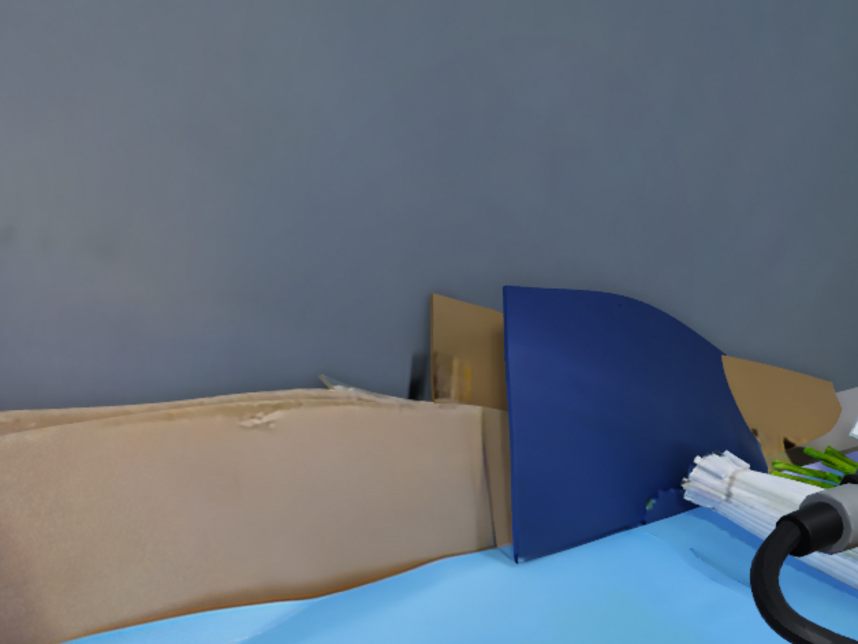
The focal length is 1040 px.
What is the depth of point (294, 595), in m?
0.70
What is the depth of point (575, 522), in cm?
80.3
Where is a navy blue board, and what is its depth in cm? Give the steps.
Location: (646, 412)
Edges: (630, 298), (641, 526)
Apparent size = √((641 - 630)² + (526 - 298)²) = 228 px
Real size ≈ 19.1 cm
Depth = focal length · real size / apparent size = 1040 · 19.1 / 228 = 87.1 cm
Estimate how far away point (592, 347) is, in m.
0.82
